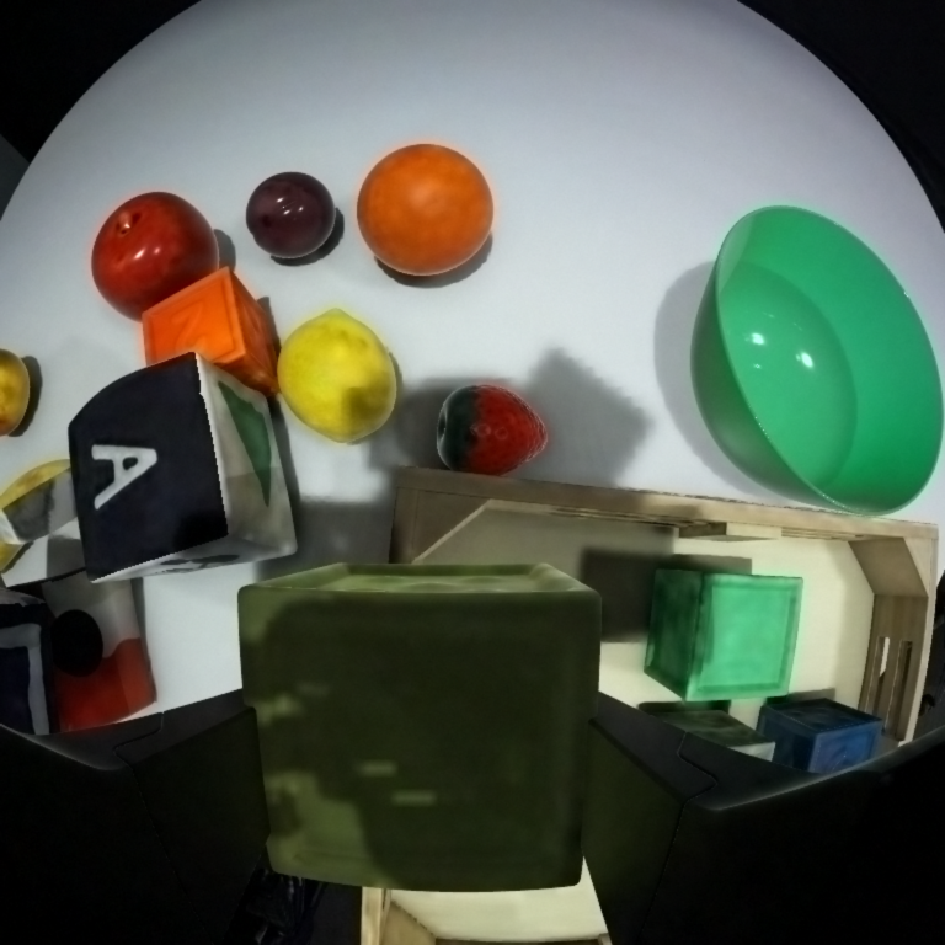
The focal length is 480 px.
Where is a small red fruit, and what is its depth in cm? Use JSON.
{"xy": [479, 443], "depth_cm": 19.6}
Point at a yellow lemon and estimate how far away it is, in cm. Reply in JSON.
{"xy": [347, 404], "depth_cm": 19.6}
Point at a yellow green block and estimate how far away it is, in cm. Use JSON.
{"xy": [359, 751], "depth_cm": 6.3}
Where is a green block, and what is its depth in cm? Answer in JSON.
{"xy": [730, 655], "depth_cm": 16.7}
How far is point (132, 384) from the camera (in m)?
0.154
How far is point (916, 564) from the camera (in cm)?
17.7
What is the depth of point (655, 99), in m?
0.287
